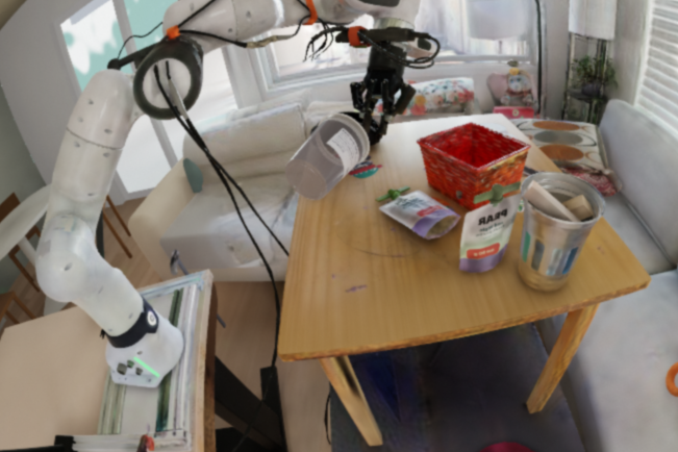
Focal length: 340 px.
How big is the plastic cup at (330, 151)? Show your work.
Physical span ≈ 16.9 cm
Edge pixels: (293, 188), (359, 123)
Span in pixels = √((359 − 293)² + (188 − 123)²) = 93 px
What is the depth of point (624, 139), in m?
1.301
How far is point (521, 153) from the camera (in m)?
0.490
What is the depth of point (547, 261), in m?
0.349
